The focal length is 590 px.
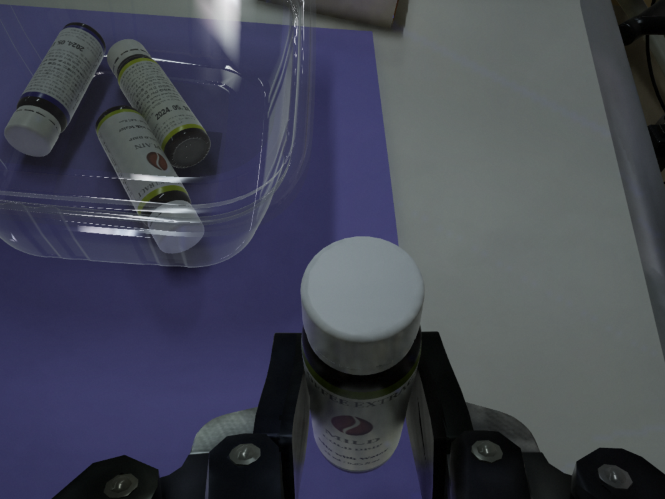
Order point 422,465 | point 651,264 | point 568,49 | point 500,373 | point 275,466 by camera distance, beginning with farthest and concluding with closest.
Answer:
point 568,49 → point 651,264 → point 500,373 → point 422,465 → point 275,466

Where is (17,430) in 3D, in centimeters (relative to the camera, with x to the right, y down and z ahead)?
(-11.8, 6.8, 22.1)

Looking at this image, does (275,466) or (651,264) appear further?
(651,264)

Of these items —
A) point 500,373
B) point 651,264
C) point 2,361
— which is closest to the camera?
point 2,361

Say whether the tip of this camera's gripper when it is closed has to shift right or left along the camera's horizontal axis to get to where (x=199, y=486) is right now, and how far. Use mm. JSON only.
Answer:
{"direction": "left", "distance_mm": 28}

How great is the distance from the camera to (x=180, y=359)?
24.4 centimetres

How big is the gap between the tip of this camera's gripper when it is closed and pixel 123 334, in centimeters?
14.0

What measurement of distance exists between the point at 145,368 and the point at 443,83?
24.3 cm

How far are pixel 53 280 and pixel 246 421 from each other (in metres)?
0.180

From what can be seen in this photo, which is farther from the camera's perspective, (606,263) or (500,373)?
(606,263)

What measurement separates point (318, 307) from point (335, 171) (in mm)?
221

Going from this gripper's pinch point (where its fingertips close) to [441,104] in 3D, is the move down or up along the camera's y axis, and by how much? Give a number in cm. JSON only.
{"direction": "up", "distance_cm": 11.5}

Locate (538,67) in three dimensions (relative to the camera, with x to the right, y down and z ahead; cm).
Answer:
(13.5, -11.9, 38.4)

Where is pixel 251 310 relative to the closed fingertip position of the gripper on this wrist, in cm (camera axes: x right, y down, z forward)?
(-4.2, -0.1, 11.8)

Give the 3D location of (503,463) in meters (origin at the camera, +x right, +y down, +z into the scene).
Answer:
(0.027, 0.034, 0.094)

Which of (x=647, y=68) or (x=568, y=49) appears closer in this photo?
(x=568, y=49)

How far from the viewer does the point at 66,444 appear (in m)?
0.220

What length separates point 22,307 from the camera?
24.8cm

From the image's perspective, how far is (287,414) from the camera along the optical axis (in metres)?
0.109

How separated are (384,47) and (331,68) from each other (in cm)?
4.4

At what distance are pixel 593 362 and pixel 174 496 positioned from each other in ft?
0.742

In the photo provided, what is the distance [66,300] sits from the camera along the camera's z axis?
0.826ft

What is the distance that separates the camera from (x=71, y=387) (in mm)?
232

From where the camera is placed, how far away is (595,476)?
0.298ft

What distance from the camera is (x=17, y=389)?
22.9cm

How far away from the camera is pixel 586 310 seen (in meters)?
0.284

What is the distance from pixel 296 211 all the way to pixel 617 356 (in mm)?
166
